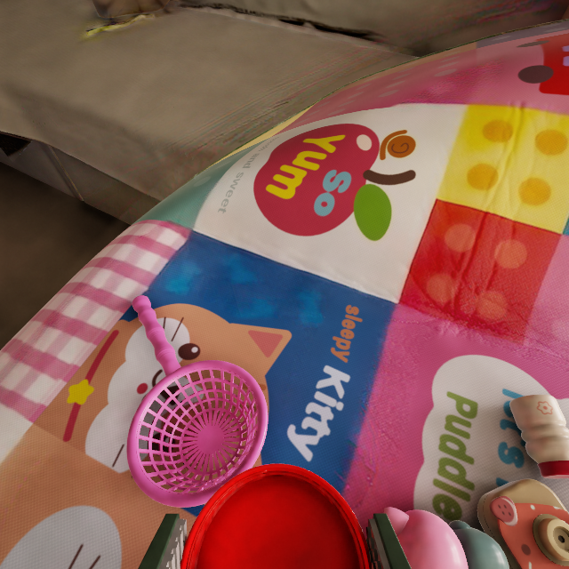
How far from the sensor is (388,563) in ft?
0.328

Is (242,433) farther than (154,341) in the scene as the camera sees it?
No

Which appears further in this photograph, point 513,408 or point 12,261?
point 12,261

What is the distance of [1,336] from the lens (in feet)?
2.696

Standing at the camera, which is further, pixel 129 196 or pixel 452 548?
pixel 129 196

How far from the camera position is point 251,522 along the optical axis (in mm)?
130

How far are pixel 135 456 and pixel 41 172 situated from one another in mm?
1226

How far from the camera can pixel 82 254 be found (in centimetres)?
98.4

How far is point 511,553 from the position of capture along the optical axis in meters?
0.167

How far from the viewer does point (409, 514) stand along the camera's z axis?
172 millimetres

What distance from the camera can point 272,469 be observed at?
0.130 metres

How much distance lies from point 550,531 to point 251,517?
0.155m

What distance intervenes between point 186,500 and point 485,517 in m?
0.163

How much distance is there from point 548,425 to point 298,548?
0.173 metres

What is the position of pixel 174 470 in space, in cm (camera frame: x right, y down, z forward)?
(-6.5, 11.1, 19.6)

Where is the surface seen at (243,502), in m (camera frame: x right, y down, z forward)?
(-0.017, 0.088, 0.134)

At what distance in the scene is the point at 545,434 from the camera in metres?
0.198

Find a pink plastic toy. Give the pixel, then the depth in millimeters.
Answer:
[173,370], 216 millimeters

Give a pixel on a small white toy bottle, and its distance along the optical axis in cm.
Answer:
[548, 428], 19.9 cm
